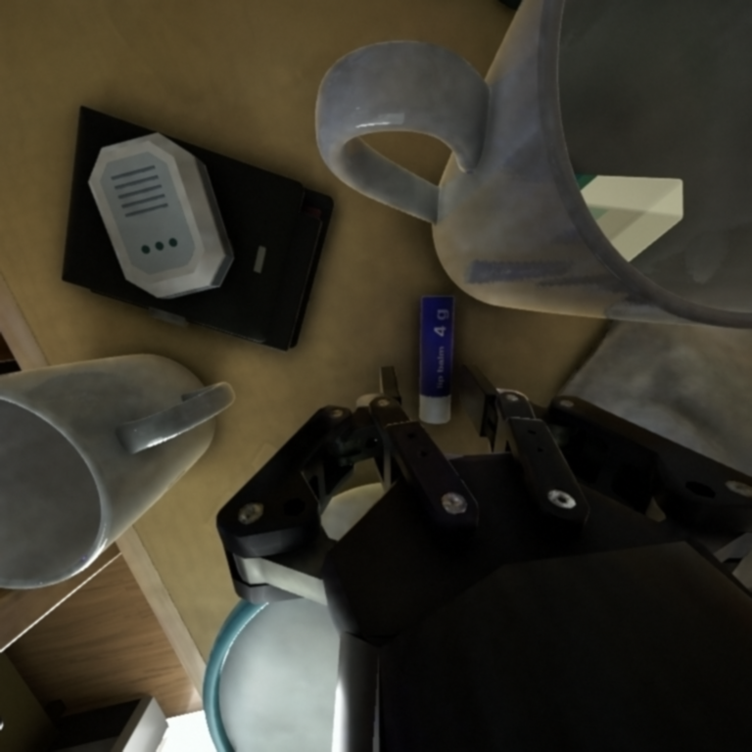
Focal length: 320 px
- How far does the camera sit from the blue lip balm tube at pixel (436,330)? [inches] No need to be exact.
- approximately 6 inches
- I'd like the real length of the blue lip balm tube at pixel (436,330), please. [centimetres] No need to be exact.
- approximately 5 centimetres
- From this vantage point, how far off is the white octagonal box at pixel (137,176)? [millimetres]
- approximately 127 millimetres
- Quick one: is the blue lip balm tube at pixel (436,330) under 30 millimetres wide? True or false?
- true
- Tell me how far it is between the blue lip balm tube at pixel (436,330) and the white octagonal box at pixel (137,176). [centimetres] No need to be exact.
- approximately 14 centimetres
